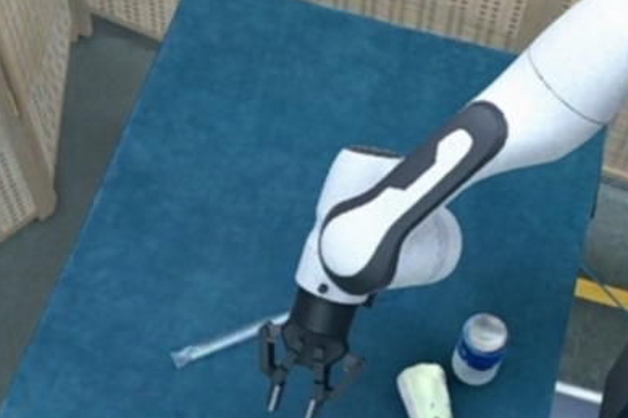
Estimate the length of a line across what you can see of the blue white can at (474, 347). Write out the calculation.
Physical size ≈ 6.3 cm
Endpoints: (458, 342), (503, 358)
Apparent size = √((503 - 458)² + (358 - 342)²) = 48 px
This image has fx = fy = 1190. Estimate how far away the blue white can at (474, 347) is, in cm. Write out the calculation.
Depth = focal length · physical size / apparent size = 1190 · 6.3 / 48 = 156.2 cm
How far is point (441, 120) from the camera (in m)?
1.85
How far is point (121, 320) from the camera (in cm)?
164.5
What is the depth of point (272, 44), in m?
1.89
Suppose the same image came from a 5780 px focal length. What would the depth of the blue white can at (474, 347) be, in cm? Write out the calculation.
Depth = focal length · physical size / apparent size = 5780 · 6.3 / 48 = 758.6 cm
